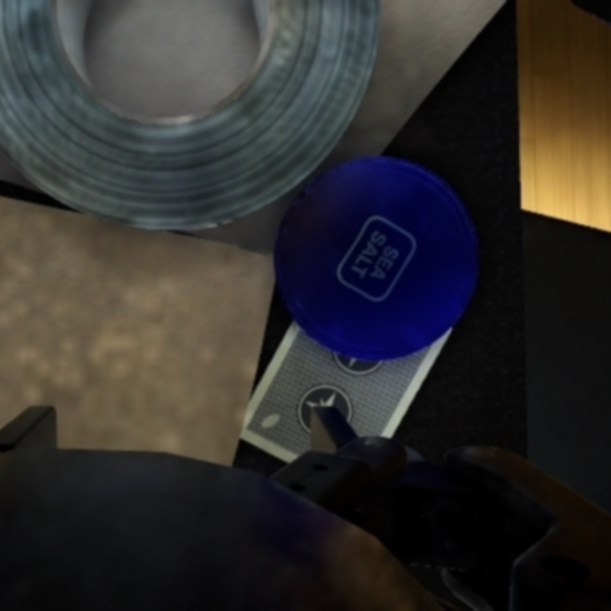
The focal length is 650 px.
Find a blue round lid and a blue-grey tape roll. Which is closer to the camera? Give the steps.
Blue round lid: at (408, 237), depth ≈ 27.4 cm
Blue-grey tape roll: at (58, 107), depth ≈ 23.1 cm
Depths: 23.1 < 27.4
Closer: blue-grey tape roll
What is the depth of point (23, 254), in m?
0.281
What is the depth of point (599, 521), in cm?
9.4
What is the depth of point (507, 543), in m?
0.123
